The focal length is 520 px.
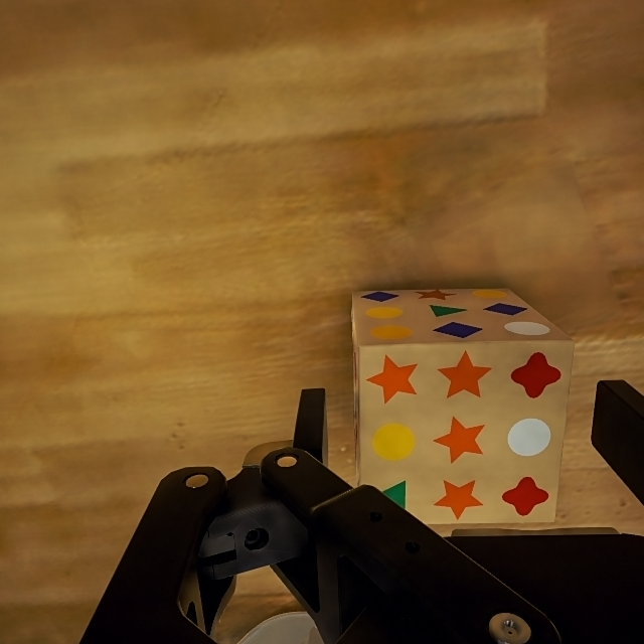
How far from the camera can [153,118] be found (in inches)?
6.92

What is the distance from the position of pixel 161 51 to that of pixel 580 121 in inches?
5.44

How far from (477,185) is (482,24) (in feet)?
0.161

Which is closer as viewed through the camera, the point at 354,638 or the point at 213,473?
the point at 354,638

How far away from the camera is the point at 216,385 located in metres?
0.205

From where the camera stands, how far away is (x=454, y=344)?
0.447ft

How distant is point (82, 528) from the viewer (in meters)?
0.228

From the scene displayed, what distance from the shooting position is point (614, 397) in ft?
0.467

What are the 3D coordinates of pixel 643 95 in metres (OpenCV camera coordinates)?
(0.104, -0.073, 0.169)

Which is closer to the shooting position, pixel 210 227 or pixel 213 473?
pixel 213 473

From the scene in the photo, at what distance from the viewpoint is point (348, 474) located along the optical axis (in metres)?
0.215

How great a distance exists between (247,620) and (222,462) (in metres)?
0.083

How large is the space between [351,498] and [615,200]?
14.7 centimetres

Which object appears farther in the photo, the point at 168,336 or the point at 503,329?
the point at 168,336

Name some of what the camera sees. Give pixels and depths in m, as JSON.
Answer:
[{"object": "multicolour puzzle cube", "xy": [496, 428], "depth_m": 0.143}]

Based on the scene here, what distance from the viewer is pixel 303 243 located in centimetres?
18.7

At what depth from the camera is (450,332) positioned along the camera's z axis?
0.143m

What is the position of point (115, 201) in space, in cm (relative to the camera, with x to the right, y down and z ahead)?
(-7.3, -4.2, 18.5)
